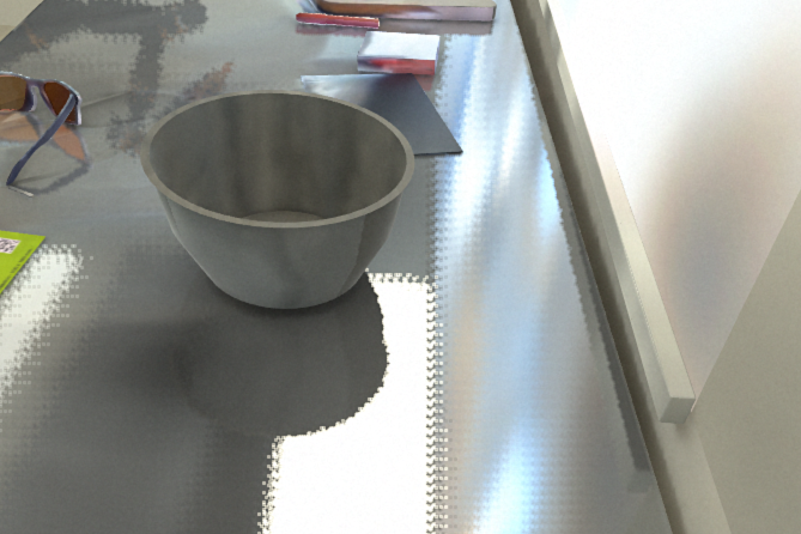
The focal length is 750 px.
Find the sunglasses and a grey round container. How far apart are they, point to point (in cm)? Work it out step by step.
Sunglasses: pixel (62, 101), depth ≈ 85.8 cm
Grey round container: pixel (309, 206), depth ≈ 76.5 cm
Offset across the image ≈ 32.0 cm
Depth offset = 85.8 − 76.5 = 9.3 cm
Total distance = √(offset across the image² + depth offset²) = √(32.0² + 9.3²) = 33.3 cm
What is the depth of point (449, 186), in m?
0.854
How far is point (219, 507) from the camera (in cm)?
51.1
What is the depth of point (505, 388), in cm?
62.3
